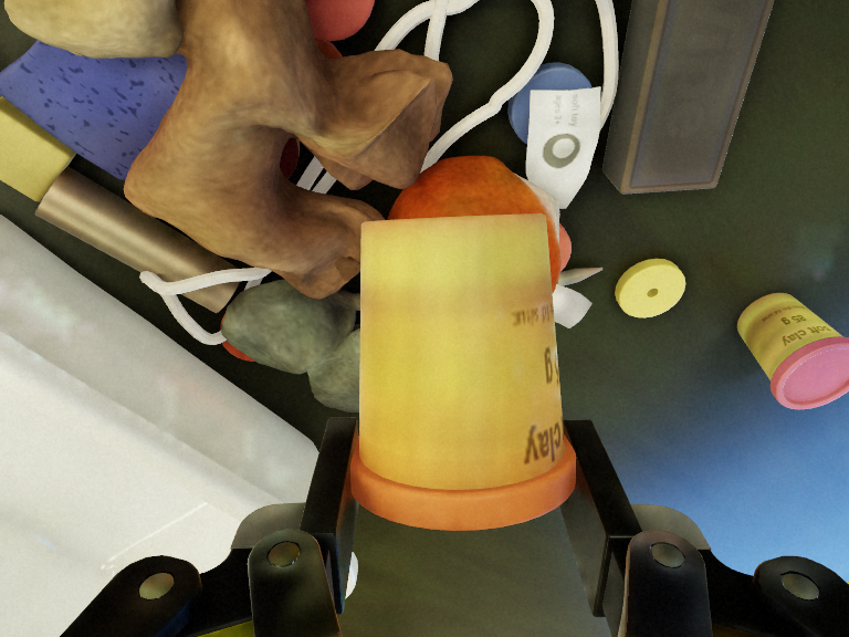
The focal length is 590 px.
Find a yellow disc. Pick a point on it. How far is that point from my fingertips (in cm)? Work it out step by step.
Where the fingertips would meet: pixel (458, 445), depth ≈ 14.5 cm
Yellow disc: pixel (648, 296), depth ≈ 34.6 cm
Forward = object depth − fingertip depth = 34.6 − 14.5 = 20.1 cm
Right of the fingertips ≈ 12.4 cm
Down from the fingertips ≈ -4.4 cm
Distance = √(forward² + right² + down²) = √(20.1² + 12.4² + (-4.4)²) = 24.0 cm
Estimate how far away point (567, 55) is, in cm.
26.5
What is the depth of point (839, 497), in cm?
52.5
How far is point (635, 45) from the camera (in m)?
0.253
